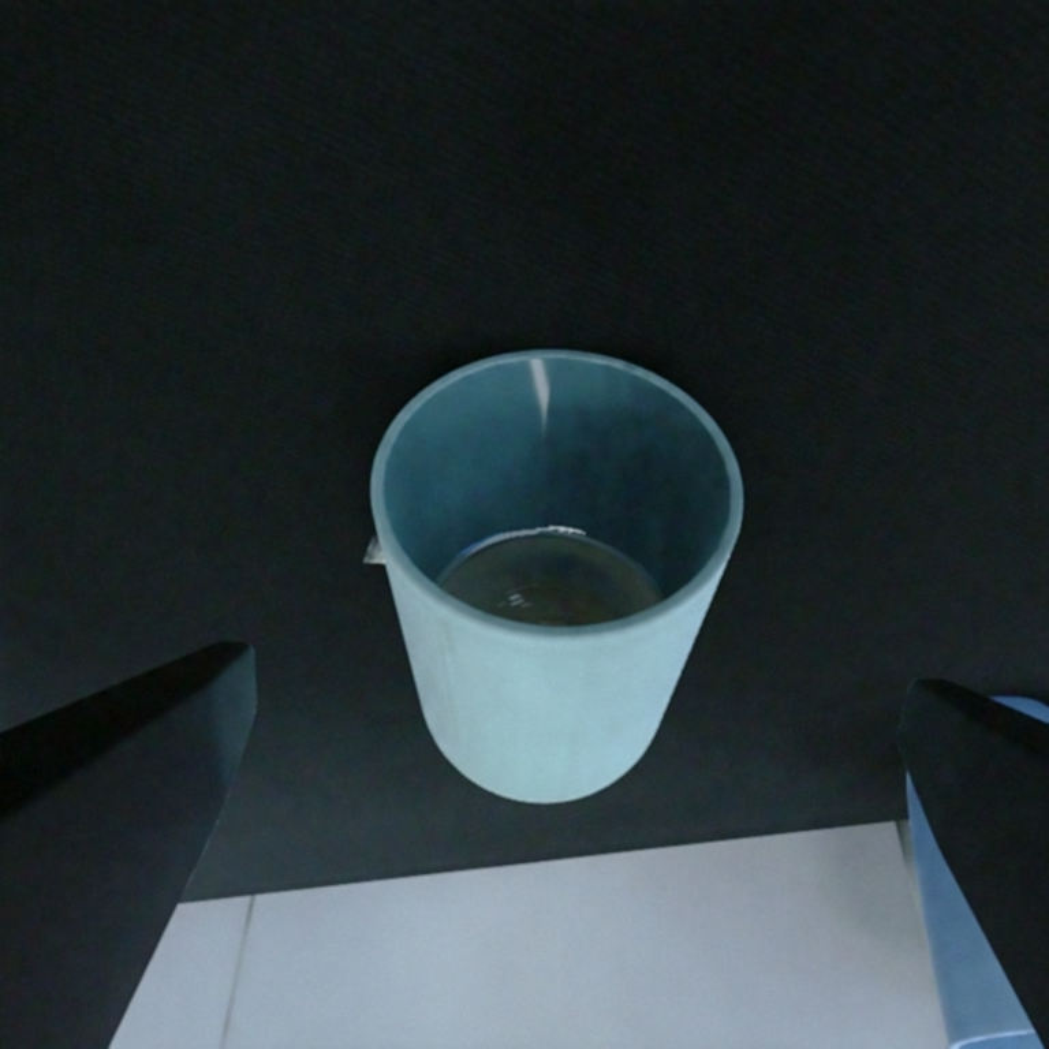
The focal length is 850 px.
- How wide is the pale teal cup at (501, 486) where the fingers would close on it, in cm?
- Looks like 6.6 centimetres.
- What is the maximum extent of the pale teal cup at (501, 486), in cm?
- My estimate is 10.2 centimetres.
